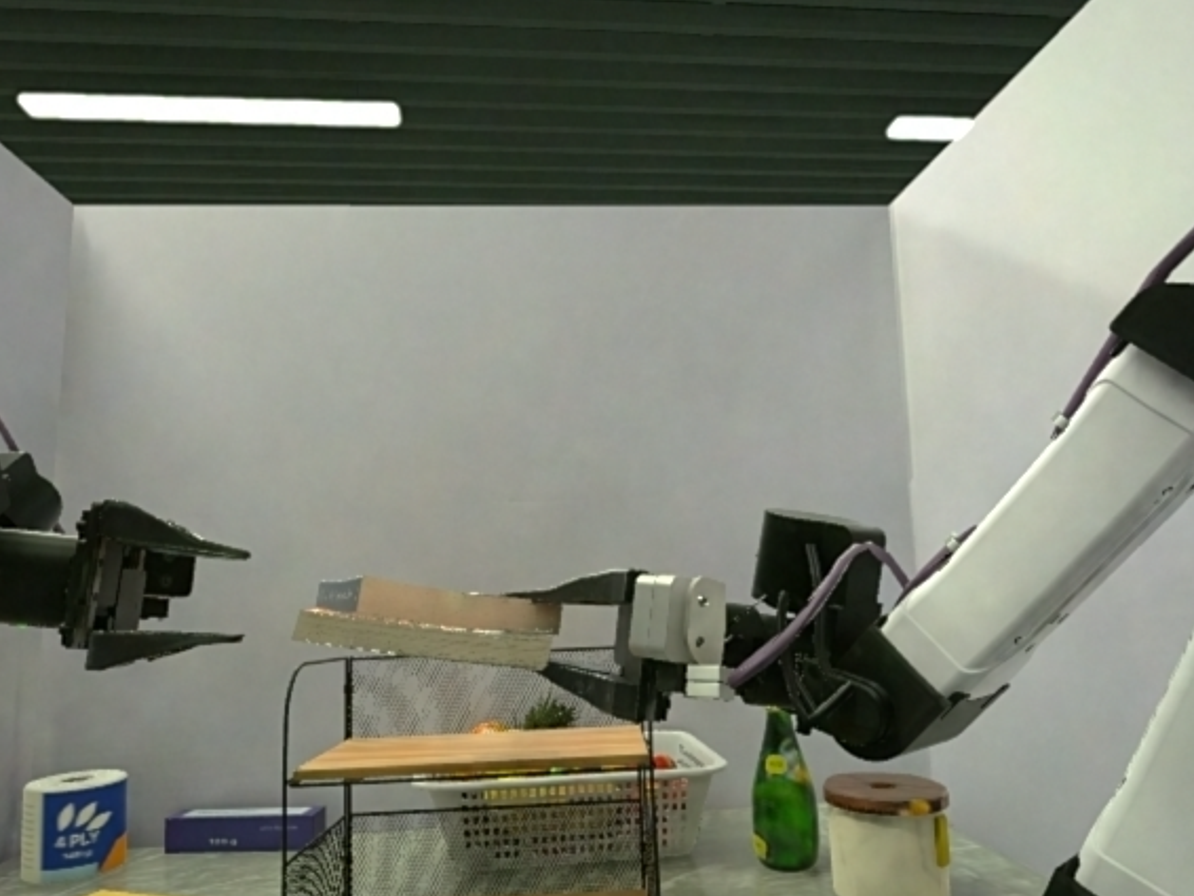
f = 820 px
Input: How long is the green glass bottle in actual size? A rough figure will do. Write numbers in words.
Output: sixteen centimetres
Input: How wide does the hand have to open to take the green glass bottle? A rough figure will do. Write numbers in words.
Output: seven centimetres
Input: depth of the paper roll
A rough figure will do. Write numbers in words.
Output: ninety-three centimetres
